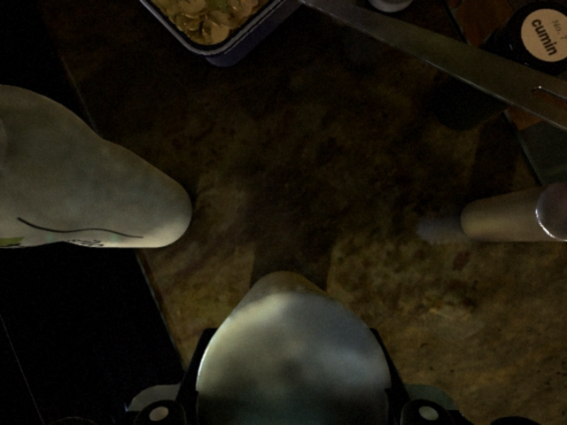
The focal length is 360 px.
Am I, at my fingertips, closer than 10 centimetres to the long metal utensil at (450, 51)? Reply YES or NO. NO
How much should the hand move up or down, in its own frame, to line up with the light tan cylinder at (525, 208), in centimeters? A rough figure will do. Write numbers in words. four centimetres up
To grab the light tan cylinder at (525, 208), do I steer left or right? right
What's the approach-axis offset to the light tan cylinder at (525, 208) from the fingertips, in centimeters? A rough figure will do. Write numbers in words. seven centimetres
